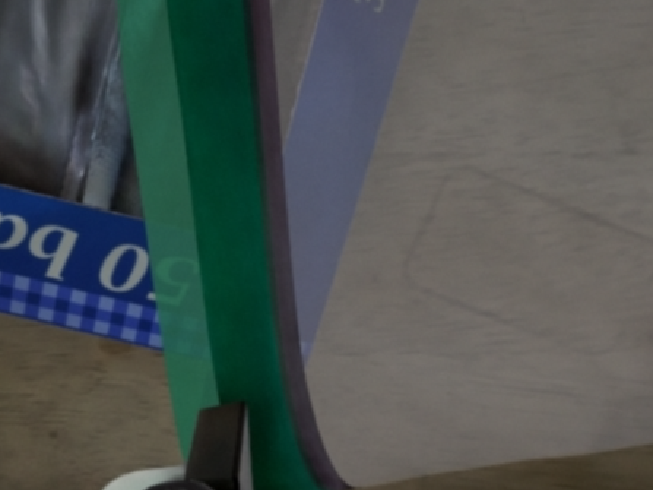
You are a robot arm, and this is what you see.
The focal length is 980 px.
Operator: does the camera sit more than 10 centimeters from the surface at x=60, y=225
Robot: yep
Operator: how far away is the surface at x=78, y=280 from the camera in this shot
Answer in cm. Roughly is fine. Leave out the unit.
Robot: 21
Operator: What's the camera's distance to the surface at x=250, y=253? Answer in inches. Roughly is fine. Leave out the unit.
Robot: 5
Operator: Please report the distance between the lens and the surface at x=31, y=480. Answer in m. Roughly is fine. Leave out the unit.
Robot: 0.32
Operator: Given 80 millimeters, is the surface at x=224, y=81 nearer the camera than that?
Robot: nope
